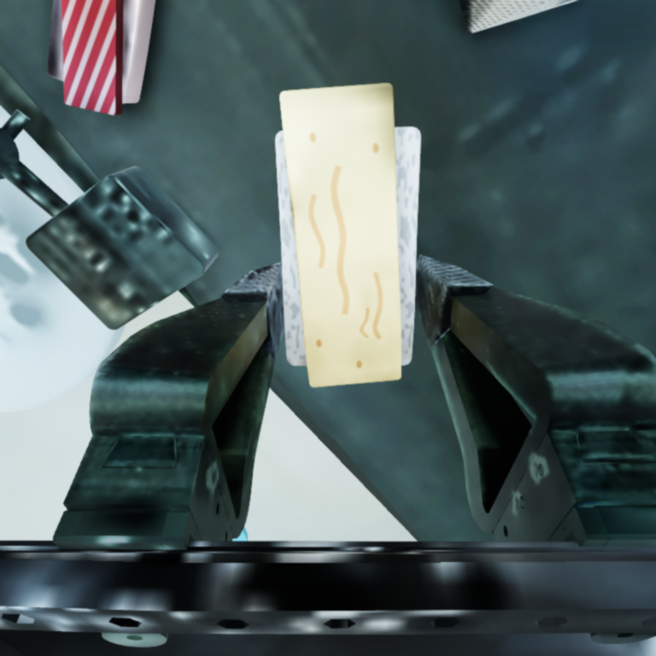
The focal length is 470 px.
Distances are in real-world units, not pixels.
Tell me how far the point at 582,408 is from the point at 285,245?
8.0 centimetres

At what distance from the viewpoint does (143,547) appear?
0.224 feet

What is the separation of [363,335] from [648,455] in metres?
0.07

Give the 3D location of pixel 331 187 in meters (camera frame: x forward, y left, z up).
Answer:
(0.110, -0.001, 0.033)

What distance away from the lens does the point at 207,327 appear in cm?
9.9

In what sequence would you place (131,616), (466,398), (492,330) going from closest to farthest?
(131,616) → (492,330) → (466,398)

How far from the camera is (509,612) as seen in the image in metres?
0.06

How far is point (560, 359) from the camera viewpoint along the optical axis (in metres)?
0.08

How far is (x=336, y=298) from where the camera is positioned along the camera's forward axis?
11.9cm

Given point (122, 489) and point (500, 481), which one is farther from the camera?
point (500, 481)

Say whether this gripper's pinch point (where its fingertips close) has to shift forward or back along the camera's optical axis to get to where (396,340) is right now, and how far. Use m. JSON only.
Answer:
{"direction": "back", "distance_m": 0.020}

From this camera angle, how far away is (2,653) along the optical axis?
0.07m

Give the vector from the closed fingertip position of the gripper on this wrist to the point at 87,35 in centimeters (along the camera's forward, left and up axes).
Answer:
(6.4, 11.4, 11.9)

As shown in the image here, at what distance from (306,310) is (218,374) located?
0.04 m

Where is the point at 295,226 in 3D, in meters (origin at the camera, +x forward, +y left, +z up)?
(0.112, 0.008, 0.024)

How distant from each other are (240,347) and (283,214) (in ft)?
0.14

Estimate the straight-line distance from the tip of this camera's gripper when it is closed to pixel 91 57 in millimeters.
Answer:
173

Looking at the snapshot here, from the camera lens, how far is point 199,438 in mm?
79

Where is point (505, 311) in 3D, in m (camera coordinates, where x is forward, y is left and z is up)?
(0.102, -0.039, 0.004)

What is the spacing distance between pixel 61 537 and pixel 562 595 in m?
0.07

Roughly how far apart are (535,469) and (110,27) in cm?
24.1

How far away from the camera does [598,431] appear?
78 mm

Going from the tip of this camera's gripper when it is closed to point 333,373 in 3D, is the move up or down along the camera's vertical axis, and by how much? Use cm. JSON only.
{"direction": "down", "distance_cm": 2.4}

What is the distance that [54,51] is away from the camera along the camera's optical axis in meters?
0.22

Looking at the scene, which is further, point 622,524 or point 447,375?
point 447,375

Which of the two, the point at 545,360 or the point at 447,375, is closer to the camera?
the point at 545,360

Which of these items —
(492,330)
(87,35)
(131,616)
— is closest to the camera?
(131,616)
